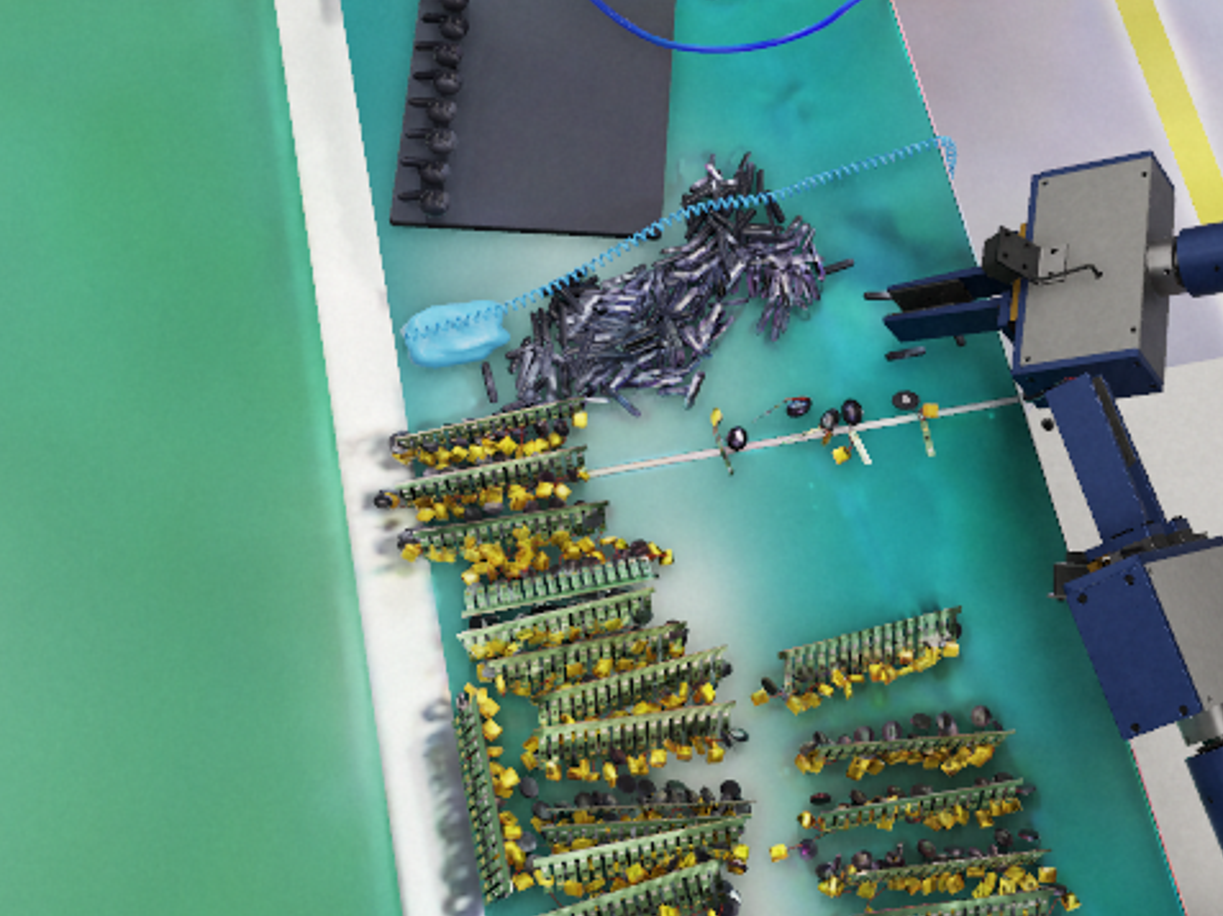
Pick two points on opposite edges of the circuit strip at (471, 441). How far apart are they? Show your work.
Actual size ≈ 12.5 cm
Edges: (392, 456), (587, 420)
Size in pixels = sqrt((587 - 392)^2 + (456 - 420)^2) = 198 px
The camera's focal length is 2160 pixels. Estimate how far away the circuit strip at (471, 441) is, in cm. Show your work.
Depth = focal length * actual size / size in pixels = 2160 * 12.5 / 198 = 136.4 cm
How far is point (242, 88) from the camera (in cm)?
153.2
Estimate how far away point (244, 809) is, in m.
1.262
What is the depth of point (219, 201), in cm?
148.0
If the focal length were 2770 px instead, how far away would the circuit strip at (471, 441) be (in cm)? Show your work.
Depth = focal length * actual size / size in pixels = 2770 * 12.5 / 198 = 174.9 cm
